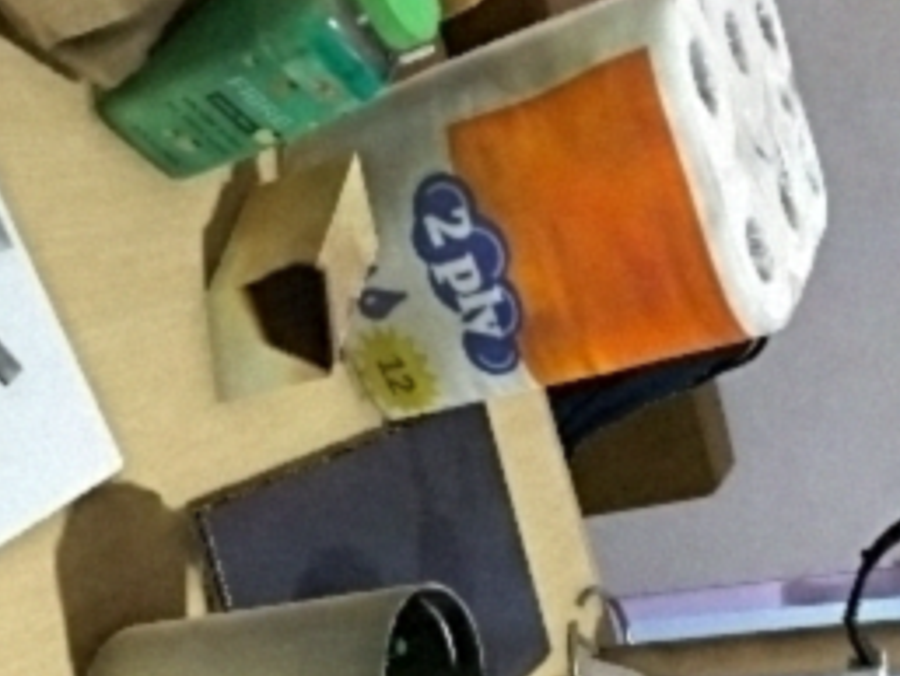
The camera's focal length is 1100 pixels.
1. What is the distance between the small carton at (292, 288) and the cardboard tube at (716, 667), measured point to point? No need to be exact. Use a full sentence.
The distance of the small carton at (292, 288) from the cardboard tube at (716, 667) is about 21 inches.
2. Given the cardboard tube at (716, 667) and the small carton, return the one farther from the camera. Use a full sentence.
Of the cardboard tube at (716, 667) and the small carton, the one with the larger depth is the cardboard tube.
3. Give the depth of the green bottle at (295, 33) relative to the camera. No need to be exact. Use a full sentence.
Along the camera's viewing axis, the green bottle at (295, 33) is 22 inches out.
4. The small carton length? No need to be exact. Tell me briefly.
End to end, the small carton spans about 6 inches.
